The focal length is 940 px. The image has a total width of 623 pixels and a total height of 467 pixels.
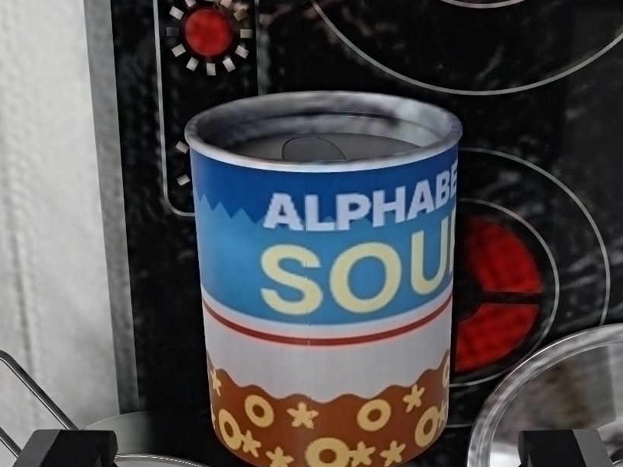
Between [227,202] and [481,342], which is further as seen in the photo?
[481,342]

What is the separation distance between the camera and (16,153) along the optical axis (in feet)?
0.894

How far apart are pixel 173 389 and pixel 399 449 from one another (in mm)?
92

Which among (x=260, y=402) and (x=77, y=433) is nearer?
(x=77, y=433)

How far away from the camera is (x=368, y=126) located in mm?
252

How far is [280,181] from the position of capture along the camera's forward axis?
199 millimetres

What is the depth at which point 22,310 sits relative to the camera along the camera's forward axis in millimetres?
291

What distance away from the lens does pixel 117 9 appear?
9.93 inches

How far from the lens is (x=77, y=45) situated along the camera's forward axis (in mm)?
261

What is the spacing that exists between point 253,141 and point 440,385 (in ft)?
0.261

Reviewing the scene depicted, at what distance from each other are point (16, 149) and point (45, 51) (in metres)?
0.030

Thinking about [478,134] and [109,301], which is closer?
[478,134]

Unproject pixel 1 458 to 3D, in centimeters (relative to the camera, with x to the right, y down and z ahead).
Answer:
(-10.1, 7.4, 31.1)

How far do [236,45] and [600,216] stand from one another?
0.368 feet

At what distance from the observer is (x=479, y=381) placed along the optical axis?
0.938 ft

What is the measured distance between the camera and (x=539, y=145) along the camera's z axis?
0.258 metres

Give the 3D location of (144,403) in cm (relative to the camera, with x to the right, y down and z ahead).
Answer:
(-5.2, 5.3, 29.5)
